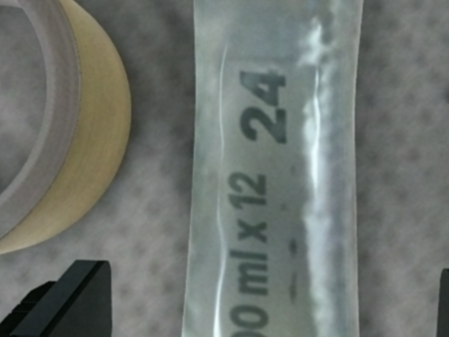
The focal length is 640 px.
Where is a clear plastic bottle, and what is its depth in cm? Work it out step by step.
Position in the image: (298, 320)
Endpoints: (194, 131), (354, 132)
Size in pixels = sqrt((354 - 194)^2 + (132 - 131)^2) = 160 px
True size ≈ 4.2 cm
Distance from the camera = focal length * true size / size in pixels = 640 * 4.2 / 160 = 16.8 cm
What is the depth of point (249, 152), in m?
0.163
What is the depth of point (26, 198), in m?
0.155
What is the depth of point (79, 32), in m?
0.166
